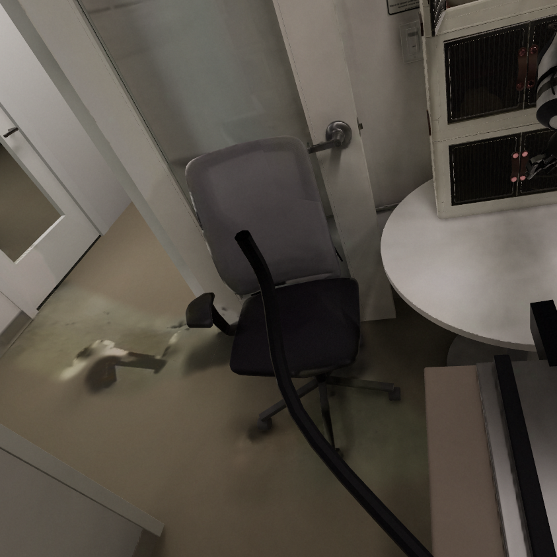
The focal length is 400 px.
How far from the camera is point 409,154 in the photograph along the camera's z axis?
1.526 metres

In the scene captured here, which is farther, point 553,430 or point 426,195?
point 426,195

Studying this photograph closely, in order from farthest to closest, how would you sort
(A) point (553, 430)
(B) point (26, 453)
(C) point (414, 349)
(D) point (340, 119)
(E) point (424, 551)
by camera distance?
(C) point (414, 349) > (D) point (340, 119) > (B) point (26, 453) > (A) point (553, 430) > (E) point (424, 551)

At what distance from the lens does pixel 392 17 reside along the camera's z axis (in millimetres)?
1254

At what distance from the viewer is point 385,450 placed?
1494 millimetres

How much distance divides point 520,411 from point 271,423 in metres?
1.351

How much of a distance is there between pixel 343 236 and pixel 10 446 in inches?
50.28

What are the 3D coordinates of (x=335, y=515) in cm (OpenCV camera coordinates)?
(21.3, 85.7, 138.9)

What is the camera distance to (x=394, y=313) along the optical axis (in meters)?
1.935

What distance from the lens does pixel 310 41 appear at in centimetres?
123.1

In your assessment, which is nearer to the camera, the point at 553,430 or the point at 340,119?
the point at 553,430

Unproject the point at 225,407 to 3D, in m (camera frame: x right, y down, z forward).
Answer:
(-0.234, 0.617, 1.930)

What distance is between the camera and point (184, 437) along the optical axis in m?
1.884

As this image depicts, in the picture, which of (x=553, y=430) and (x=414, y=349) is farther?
(x=414, y=349)

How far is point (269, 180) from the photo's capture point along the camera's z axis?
139.4 cm

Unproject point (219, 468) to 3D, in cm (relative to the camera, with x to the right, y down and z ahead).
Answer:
(-23.6, 80.3, 170.3)

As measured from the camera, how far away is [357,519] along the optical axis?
1.354m

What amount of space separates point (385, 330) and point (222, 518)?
1.077 meters

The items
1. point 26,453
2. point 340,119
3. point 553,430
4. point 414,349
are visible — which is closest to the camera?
point 553,430

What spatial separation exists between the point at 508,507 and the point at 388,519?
0.160 meters

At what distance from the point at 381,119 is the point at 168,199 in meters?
0.903

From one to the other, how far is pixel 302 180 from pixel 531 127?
697 mm

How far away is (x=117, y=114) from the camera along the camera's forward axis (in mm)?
1527
